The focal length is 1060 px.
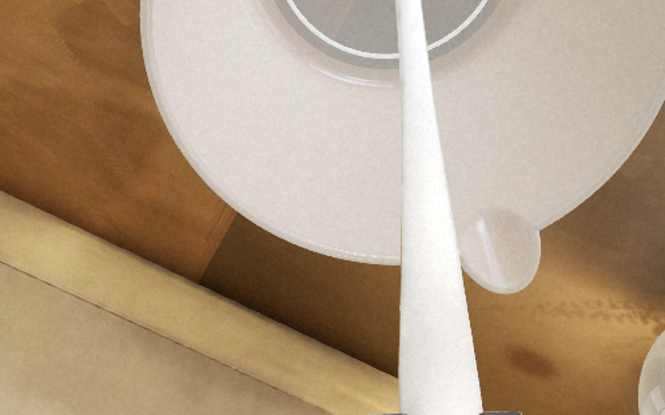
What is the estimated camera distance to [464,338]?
166mm

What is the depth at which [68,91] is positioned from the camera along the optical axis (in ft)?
1.307

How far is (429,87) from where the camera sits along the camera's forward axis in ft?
0.585

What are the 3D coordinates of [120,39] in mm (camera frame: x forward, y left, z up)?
(391, 78, 62)

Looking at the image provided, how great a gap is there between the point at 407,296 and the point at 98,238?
0.274 metres

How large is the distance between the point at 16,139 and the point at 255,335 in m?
0.121

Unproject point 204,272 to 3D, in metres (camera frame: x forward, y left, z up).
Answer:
(0.430, 0.052, -0.027)

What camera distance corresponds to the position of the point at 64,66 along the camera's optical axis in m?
0.394

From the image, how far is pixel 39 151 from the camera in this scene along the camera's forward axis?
0.408m

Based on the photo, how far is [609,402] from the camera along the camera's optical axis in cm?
45.8

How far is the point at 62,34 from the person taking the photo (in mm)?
389

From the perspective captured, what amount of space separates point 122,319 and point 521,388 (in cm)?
17.7

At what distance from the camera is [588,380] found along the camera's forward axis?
17.87 inches
